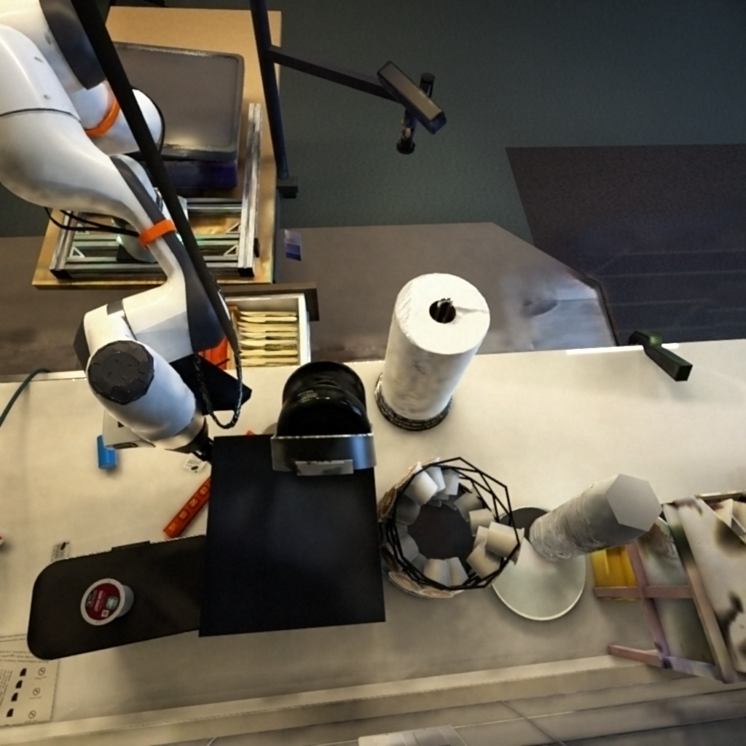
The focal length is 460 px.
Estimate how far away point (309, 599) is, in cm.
51.6
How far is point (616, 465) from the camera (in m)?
0.942
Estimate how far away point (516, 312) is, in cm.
213.2
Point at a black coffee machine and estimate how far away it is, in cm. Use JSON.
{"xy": [280, 546], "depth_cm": 53.8}
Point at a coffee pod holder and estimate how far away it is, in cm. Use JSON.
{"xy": [449, 568], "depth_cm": 72.4}
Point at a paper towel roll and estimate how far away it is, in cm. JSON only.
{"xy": [412, 373], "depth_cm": 73.9}
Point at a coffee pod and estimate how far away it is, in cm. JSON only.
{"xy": [425, 490], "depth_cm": 64.9}
